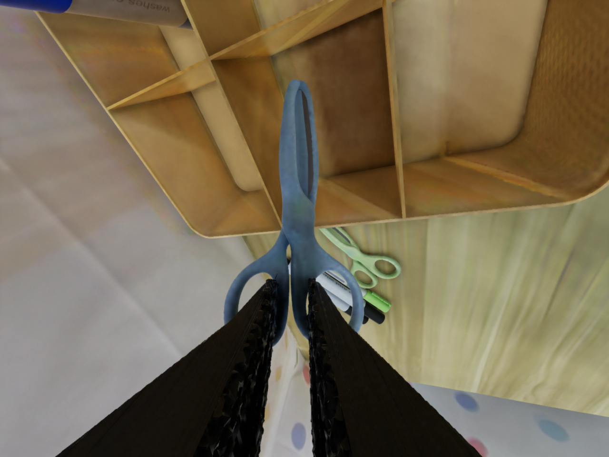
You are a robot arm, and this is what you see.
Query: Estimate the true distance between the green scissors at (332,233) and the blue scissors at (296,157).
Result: 0.152 meters
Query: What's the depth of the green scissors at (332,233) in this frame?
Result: 0.249 meters
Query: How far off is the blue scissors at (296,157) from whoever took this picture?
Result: 0.106 meters
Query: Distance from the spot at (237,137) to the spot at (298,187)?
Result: 0.145 meters
